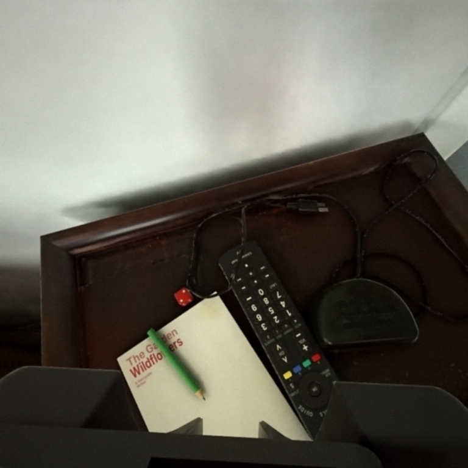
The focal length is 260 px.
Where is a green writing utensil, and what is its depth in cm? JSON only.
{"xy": [183, 373], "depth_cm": 25.8}
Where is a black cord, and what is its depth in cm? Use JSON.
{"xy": [387, 282], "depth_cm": 28.2}
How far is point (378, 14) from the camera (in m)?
0.230
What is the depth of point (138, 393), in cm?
25.8
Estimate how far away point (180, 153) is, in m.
0.313
